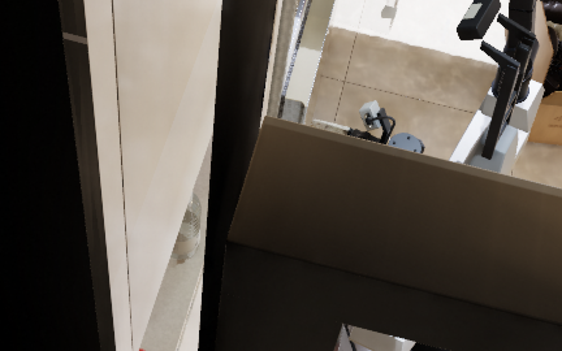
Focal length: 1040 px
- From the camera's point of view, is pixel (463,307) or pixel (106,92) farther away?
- Pixel (106,92)
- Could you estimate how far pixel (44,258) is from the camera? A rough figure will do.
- 107 cm
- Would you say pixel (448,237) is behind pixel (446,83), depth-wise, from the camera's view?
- No
